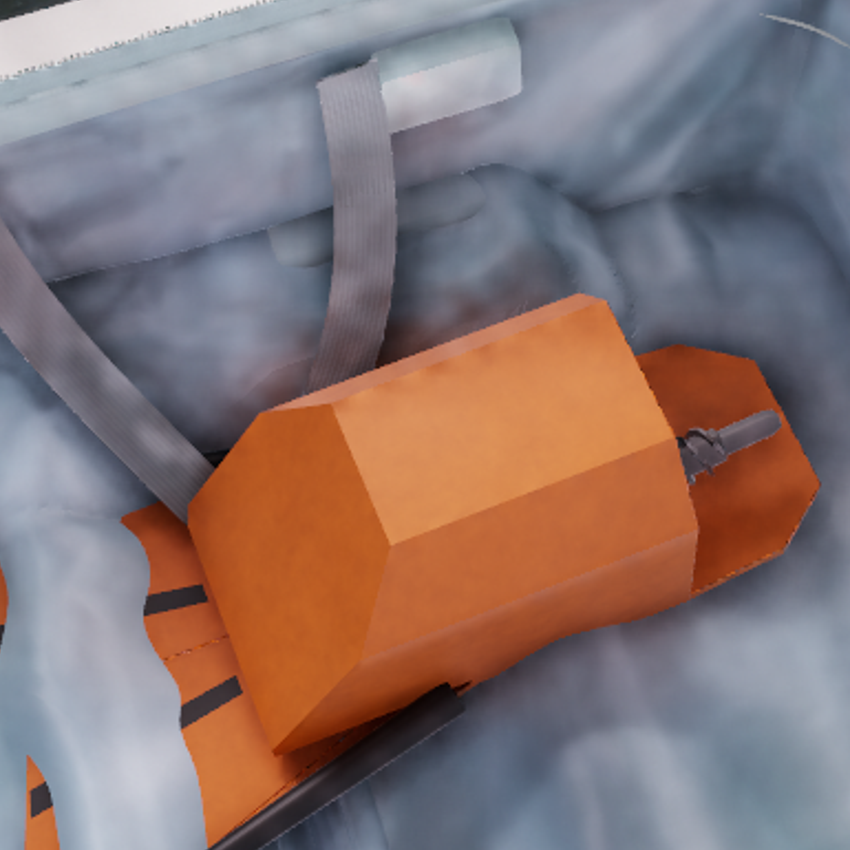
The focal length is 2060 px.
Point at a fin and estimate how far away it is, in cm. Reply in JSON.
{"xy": [542, 504], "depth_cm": 52.0}
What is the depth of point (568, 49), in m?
0.58
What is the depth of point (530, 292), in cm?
59.3
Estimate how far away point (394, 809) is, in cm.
56.8
